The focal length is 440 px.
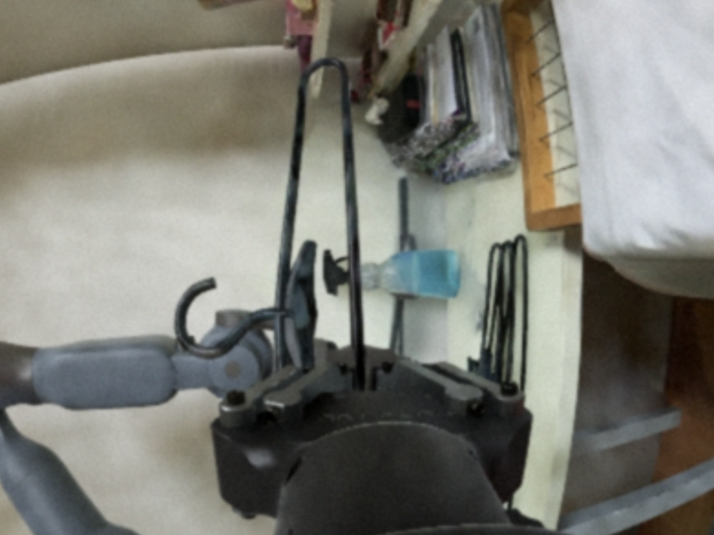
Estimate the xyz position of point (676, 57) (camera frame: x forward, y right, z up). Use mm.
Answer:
(200, 201, 130)

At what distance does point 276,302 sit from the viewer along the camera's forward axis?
236mm

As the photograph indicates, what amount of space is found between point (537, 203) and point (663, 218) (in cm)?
24.2

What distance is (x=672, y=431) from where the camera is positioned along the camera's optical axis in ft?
3.162

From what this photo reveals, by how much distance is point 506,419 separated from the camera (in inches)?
4.48

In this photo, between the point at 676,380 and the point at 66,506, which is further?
the point at 676,380

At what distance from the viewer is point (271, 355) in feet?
1.561

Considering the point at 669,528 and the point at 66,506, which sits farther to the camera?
the point at 669,528

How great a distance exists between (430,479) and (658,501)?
0.845m

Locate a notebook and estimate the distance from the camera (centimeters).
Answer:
[466, 112], 59.6 centimeters

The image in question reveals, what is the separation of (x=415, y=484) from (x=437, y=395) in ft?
0.217

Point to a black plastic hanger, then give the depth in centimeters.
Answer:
(291,333), 23.0 centimeters

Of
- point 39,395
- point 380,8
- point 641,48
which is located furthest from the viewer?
point 380,8

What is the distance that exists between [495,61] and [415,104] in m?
0.147

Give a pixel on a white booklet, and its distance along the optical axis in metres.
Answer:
[481,62], 0.562 metres

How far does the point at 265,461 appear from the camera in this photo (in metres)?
0.099

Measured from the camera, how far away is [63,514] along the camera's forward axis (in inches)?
13.39

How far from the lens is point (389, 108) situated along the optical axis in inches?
28.57

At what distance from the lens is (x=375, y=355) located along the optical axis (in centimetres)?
18.7

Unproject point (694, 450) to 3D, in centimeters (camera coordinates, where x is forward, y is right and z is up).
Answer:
(86.7, 92.5, -48.0)
